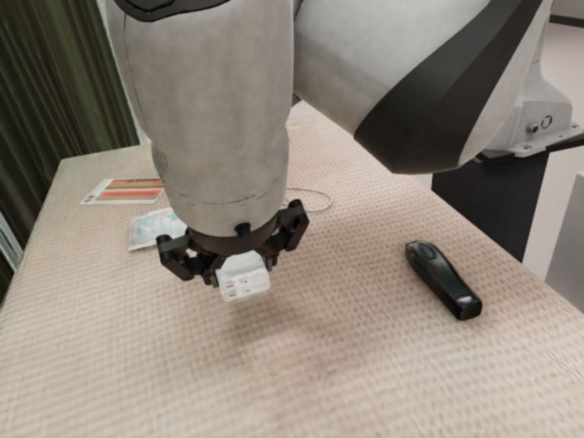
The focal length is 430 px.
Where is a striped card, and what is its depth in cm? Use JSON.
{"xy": [115, 195], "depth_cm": 75.5}
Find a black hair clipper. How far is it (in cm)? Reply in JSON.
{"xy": [459, 290], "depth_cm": 45.0}
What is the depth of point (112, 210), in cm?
71.4
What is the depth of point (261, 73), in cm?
18.8
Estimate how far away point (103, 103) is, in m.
1.127
